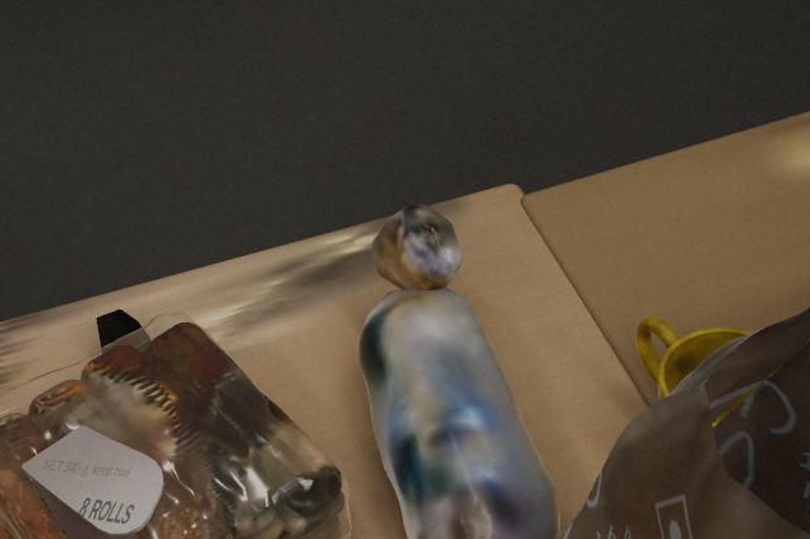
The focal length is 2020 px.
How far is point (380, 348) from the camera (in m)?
1.416
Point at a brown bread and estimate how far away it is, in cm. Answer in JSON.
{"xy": [236, 529], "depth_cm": 130.1}
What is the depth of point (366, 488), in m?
1.430
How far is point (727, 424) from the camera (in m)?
1.250
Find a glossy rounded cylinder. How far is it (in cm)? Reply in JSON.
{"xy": [454, 399], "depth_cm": 136.7}
